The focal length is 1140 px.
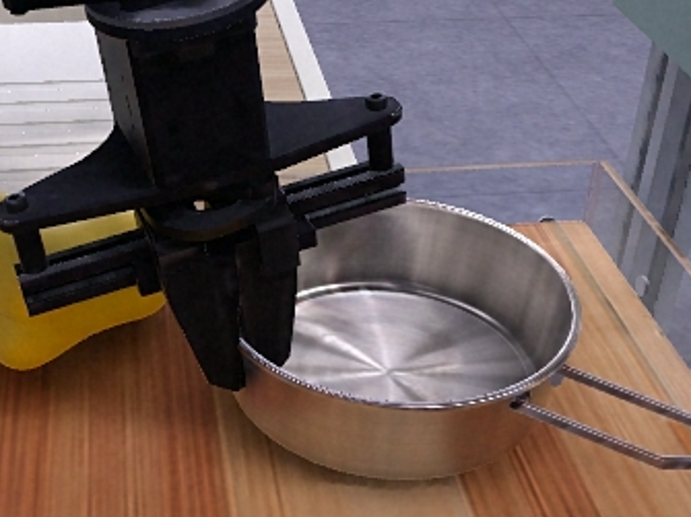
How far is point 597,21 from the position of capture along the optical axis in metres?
2.031

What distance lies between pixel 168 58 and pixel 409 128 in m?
1.421

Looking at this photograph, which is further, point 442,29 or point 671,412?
point 442,29

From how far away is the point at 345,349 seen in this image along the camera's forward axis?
33.6cm

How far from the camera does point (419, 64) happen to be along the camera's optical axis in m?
1.839

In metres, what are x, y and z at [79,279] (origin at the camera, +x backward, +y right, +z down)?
(-0.270, -0.064, 0.005)

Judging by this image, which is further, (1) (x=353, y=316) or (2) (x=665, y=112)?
(2) (x=665, y=112)

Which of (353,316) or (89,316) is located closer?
(89,316)

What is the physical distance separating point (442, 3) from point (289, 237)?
1.870 meters

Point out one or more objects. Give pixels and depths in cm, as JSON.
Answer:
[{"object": "silver pan", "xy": [397, 373], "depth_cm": 32.8}]

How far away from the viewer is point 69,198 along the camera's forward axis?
25.6 centimetres

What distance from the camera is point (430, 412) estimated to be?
0.903ft

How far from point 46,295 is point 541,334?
0.145 m

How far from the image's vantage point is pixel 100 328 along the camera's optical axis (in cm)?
32.8

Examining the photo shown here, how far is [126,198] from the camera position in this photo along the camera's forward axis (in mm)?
254

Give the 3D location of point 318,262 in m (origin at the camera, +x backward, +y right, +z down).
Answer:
(-0.357, -0.008, 0.001)

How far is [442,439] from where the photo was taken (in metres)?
0.282

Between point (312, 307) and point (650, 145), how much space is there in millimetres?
444
